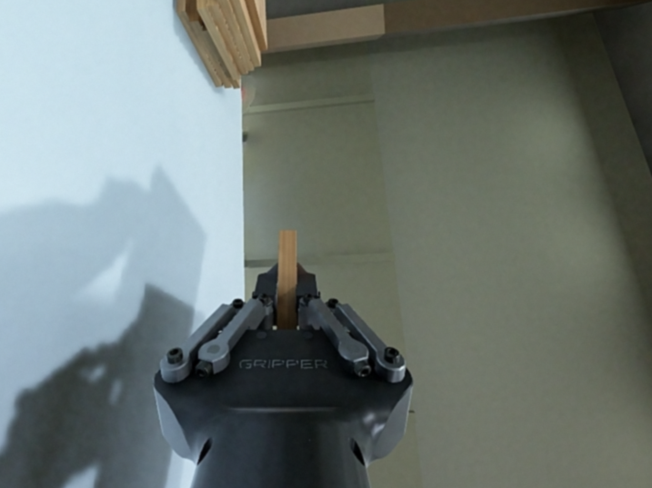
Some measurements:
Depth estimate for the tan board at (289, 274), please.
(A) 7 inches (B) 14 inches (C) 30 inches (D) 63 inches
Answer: A
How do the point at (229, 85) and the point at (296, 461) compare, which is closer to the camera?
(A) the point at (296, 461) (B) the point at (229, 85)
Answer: A
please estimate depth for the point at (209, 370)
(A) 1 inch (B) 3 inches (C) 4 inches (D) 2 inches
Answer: C
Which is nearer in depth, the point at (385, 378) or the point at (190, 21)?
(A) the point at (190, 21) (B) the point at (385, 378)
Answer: B
